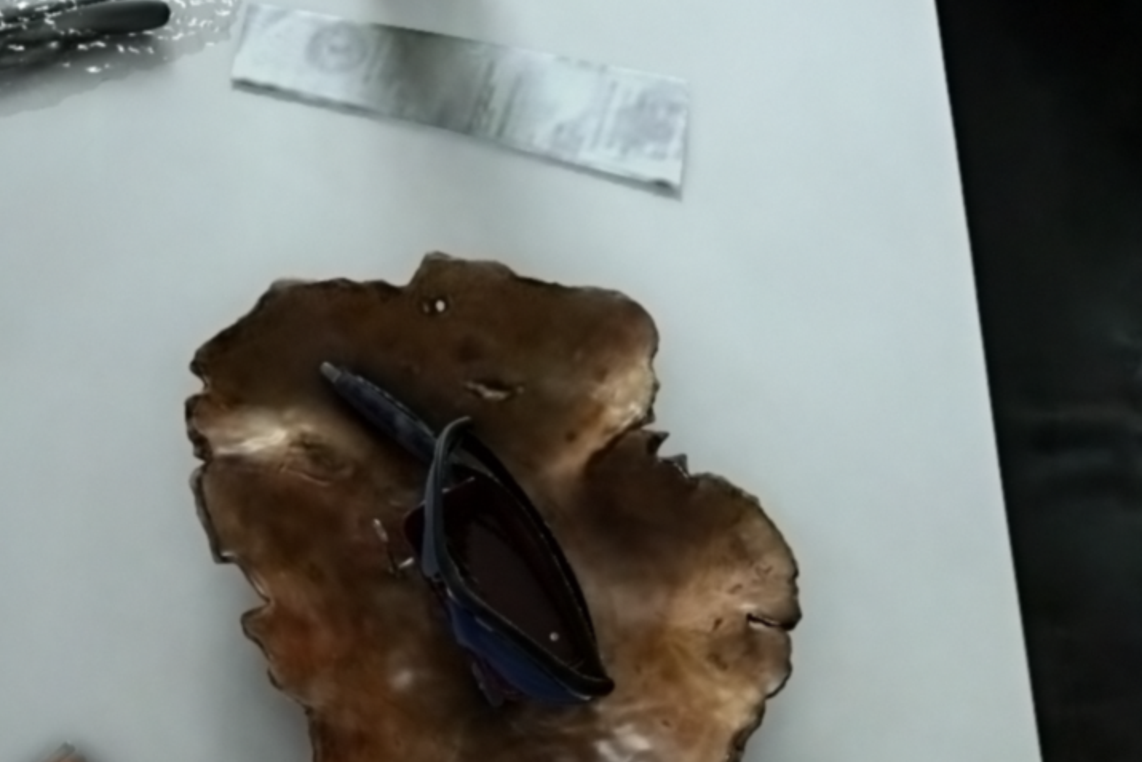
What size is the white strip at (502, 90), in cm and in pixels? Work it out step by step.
Real size ≈ 24.9 cm
Opposite edges: (243, 28), (685, 135)
Apparent size = √((685 − 243)² + (135 − 28)²) = 455 px
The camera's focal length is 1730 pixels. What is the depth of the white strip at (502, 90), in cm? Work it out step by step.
Distance from the camera = focal length × real size ÷ apparent size = 1730 × 24.9 ÷ 455 = 94.7 cm
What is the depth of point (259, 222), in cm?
88.9
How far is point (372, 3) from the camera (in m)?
0.964
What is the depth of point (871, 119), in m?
0.955
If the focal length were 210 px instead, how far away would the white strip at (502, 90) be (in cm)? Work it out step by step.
Distance from the camera = focal length × real size ÷ apparent size = 210 × 24.9 ÷ 455 = 11.5 cm
